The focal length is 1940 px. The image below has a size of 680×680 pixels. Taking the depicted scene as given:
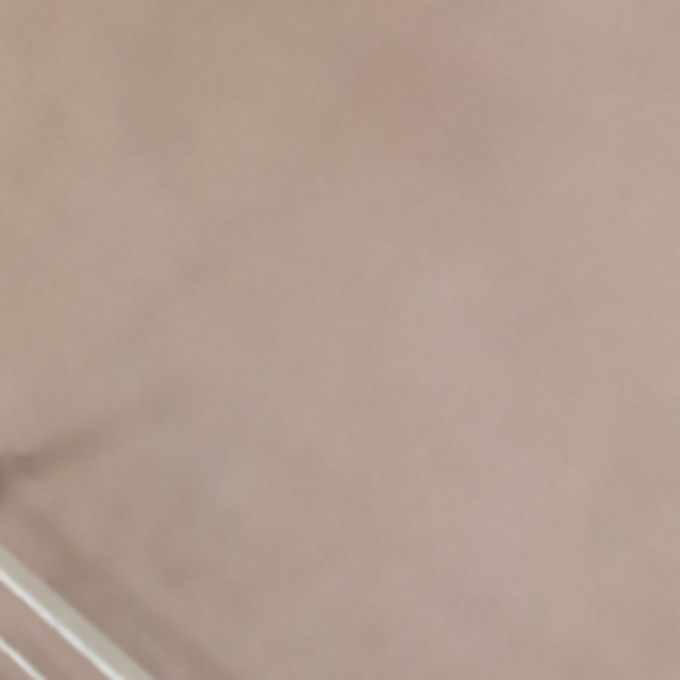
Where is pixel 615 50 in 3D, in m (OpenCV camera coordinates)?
(0.062, -0.065, 0.442)

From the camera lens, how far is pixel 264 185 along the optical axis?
52.5 cm

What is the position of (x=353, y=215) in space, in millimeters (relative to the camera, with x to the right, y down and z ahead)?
(3, -32, 502)

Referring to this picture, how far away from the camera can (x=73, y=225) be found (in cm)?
58.4

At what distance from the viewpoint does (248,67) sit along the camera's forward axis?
0.527 m

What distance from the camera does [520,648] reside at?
1.544 ft

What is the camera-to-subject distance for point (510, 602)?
47.2cm

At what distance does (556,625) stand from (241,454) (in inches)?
4.52

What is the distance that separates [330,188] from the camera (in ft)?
1.665

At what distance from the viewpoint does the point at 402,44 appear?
1.599 ft

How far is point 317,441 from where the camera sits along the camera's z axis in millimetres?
516

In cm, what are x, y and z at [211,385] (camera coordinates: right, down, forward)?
(-3.6, 1.3, 54.4)

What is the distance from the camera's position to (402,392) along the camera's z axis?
493 mm

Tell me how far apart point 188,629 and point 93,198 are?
13.1 centimetres
